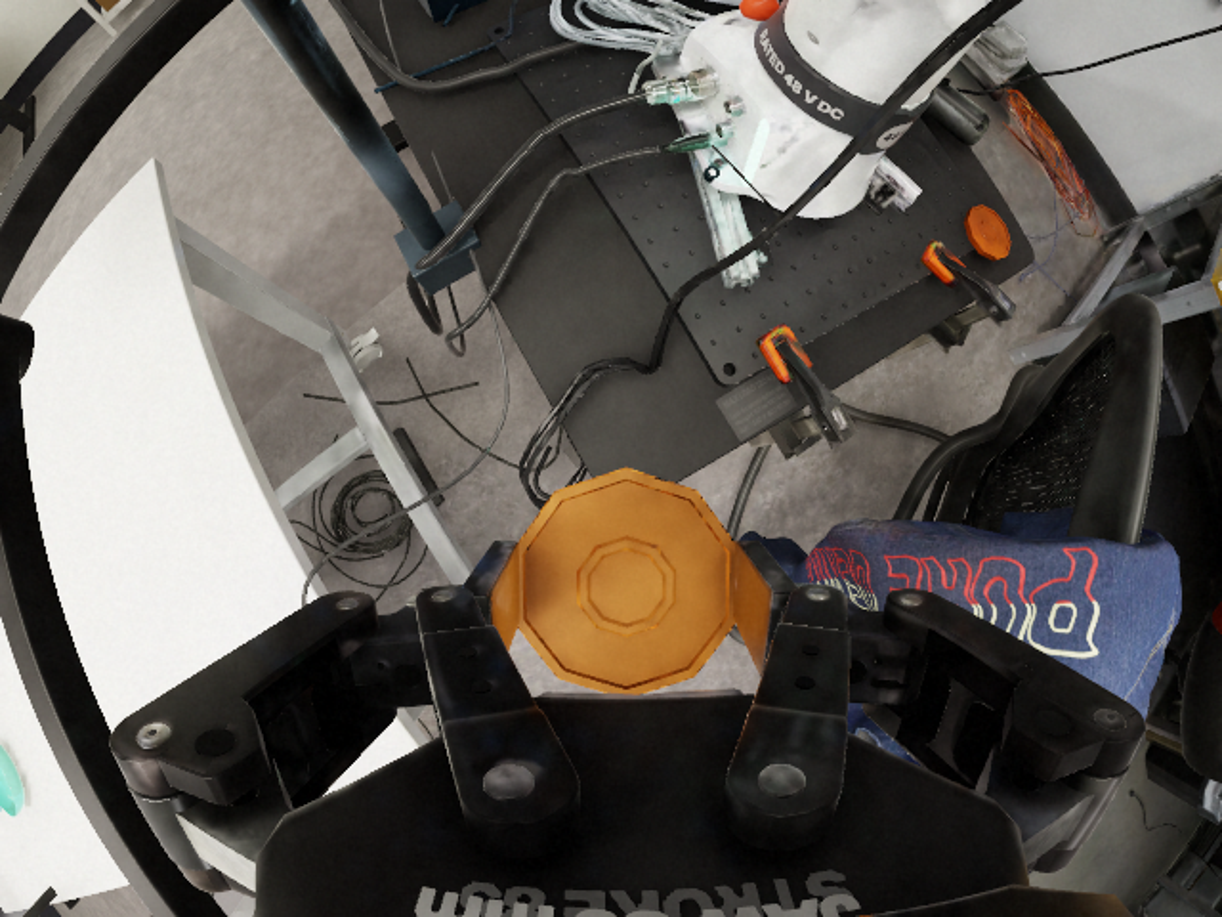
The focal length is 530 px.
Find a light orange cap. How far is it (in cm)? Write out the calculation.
Pixel: (621, 591)
Opposite edges: (519, 579), (732, 583)
Size in the image = √((732 − 519)² + (583 − 579)²) = 213 px
True size ≈ 5.8 cm
Depth = focal length × true size ÷ size in the image = 530 × 5.8 ÷ 213 = 14.4 cm
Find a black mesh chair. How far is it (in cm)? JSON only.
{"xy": [982, 459], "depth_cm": 58.3}
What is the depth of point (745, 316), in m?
0.424
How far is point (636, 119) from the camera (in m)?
0.427
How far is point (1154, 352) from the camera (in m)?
0.248
